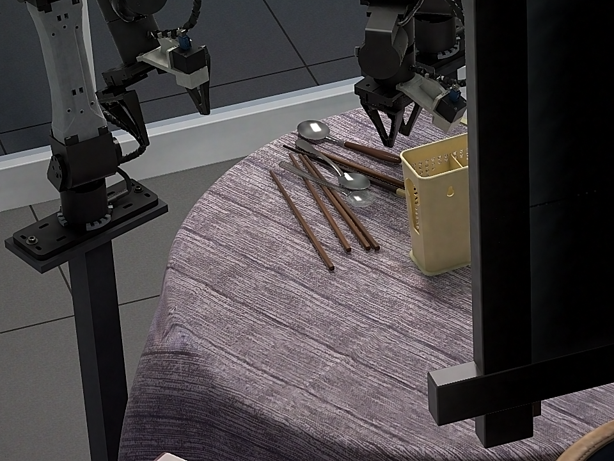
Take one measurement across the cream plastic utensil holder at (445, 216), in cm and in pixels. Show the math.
Physical size ≈ 17.2 cm
Edges: (433, 142), (445, 272)
Size in the image = √((445 − 433)² + (272 − 142)²) = 131 px
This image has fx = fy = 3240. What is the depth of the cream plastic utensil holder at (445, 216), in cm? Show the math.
Depth = focal length × physical size / size in the image = 3240 × 17.2 / 131 = 425.4 cm
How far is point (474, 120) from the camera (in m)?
2.872
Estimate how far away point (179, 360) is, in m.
4.122
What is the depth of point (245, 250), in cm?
428.4
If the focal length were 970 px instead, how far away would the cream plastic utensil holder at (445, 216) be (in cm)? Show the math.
Depth = focal length × physical size / size in the image = 970 × 17.2 / 131 = 127.4 cm
